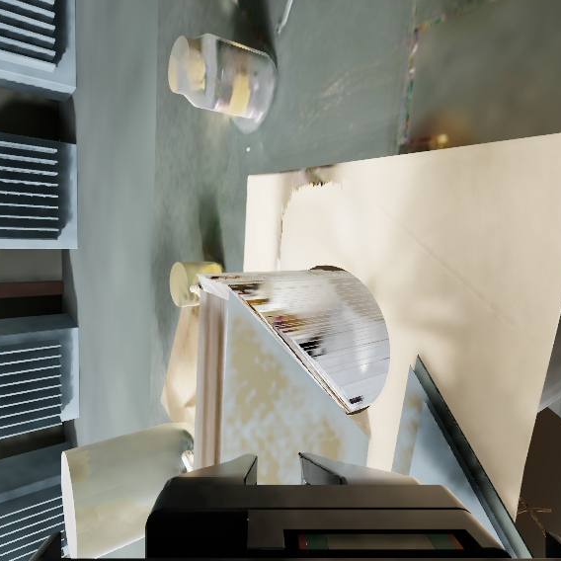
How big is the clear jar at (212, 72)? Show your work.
Real size ≈ 30.5 cm
Opposite edges: (169, 63), (276, 86)
Apparent size = √((276 - 169)² + (86 - 63)²) = 109 px
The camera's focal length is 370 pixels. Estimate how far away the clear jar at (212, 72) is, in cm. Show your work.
Depth = focal length × real size / apparent size = 370 × 30.5 / 109 = 103.5 cm
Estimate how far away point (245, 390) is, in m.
0.206
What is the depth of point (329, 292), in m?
0.238
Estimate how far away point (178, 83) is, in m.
0.998
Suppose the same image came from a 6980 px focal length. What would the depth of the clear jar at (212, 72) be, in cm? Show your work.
Depth = focal length × real size / apparent size = 6980 × 30.5 / 109 = 1953.1 cm
